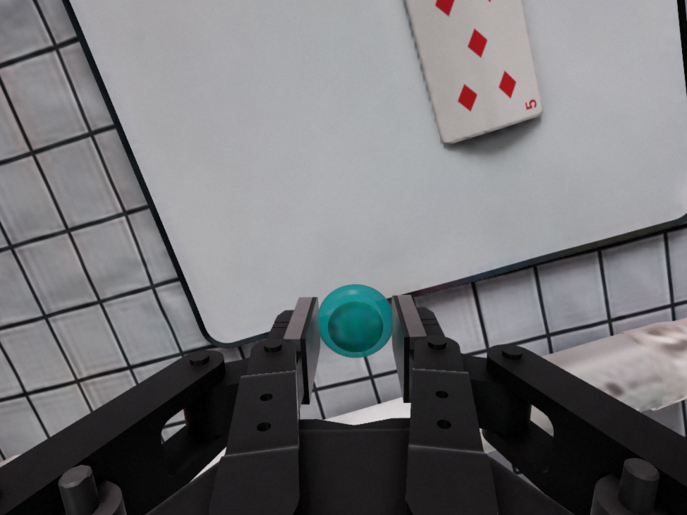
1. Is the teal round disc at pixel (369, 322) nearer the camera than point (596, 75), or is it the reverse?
the teal round disc at pixel (369, 322)
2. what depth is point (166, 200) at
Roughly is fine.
~24 centimeters
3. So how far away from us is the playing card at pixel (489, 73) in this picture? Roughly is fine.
~21 centimeters
